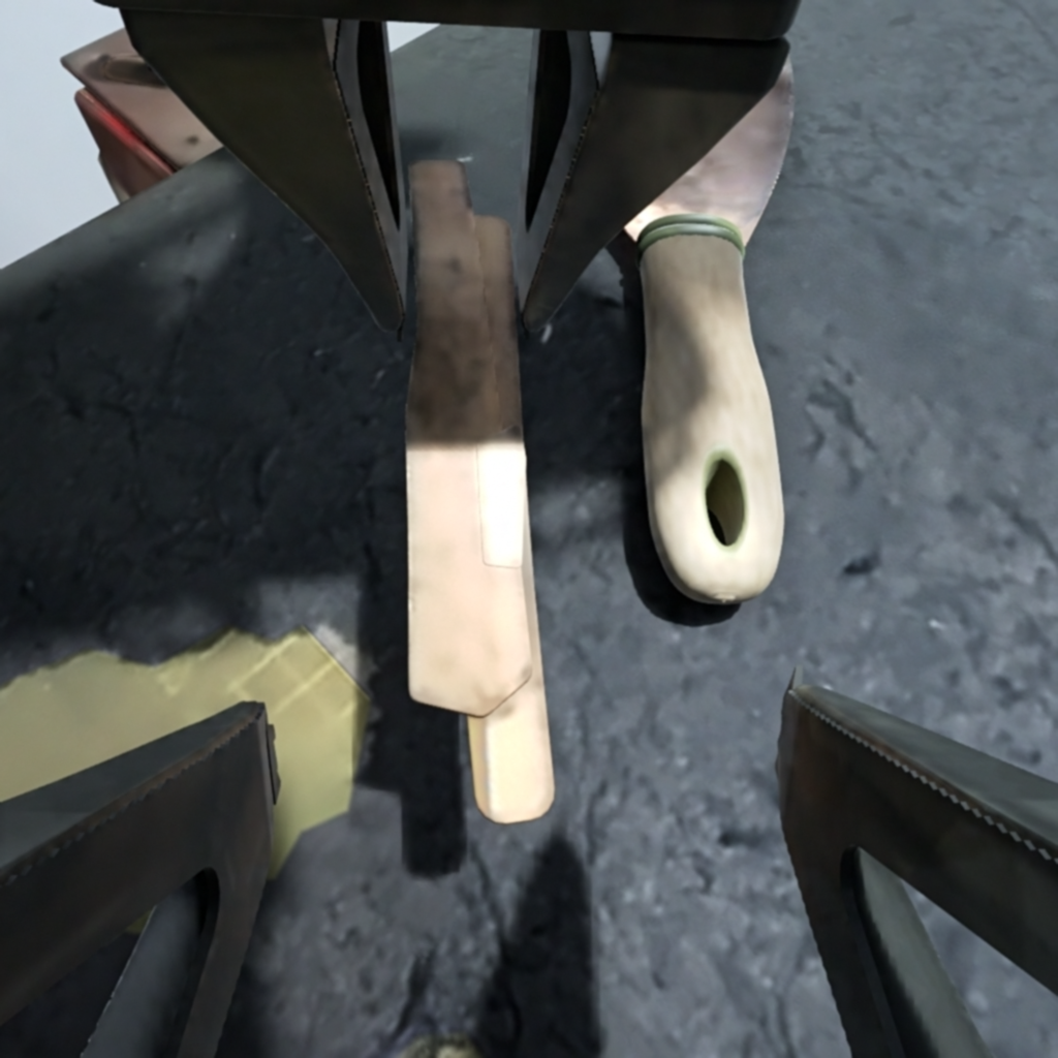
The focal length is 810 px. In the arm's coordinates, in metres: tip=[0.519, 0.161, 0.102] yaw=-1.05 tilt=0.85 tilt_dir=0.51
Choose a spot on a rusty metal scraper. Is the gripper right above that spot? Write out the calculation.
Rusty metal scraper: at (692, 243)
Going straight down, the gripper lands at: (528, 779)
Error right in the picture: about 0.041 m
Error up in the picture: about 0.132 m
Picture right, in the arm's axes = (cos(yaw), sin(yaw)) = (cos(-1.05), sin(-1.05)) = (0.498, -0.867)
Picture up, in the arm's axes = (-sin(yaw), cos(yaw)) = (0.867, 0.498)
Move = error right * picture right + error up * picture up = 0.041 * (0.498, -0.867) + 0.132 * (0.867, 0.498) = (0.135, 0.030) m
New position = tip + move = (0.519, 0.161) + (0.135, 0.030) = (0.654, 0.191) m
Distance to move = sqrt(0.135^2 + 0.030^2) = 0.138 m
Lined up (within 0.02 m)? 0.138 >= 0.02, so no
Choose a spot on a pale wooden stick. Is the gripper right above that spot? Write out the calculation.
Pale wooden stick: at (459, 510)
Going straight down, the gripper lands at: (528, 779)
Error right in the picture: about -0.011 m
Error up in the picture: about 0.042 m
Picture right, in the arm's axes = (cos(yaw), sin(yaw)) = (cos(-1.05), sin(-1.05)) = (0.498, -0.867)
Picture up, in the arm's axes = (-sin(yaw), cos(yaw)) = (0.867, 0.498)
Move = error right * picture right + error up * picture up = -0.011 * (0.498, -0.867) + 0.042 * (0.867, 0.498) = (0.031, 0.030) m
New position = tip + move = (0.519, 0.161) + (0.031, 0.030) = (0.550, 0.191) m
Distance to move = sqrt(0.031^2 + 0.030^2) = 0.043 m
Lined up (within 0.02 m)? 0.043 >= 0.02, so no
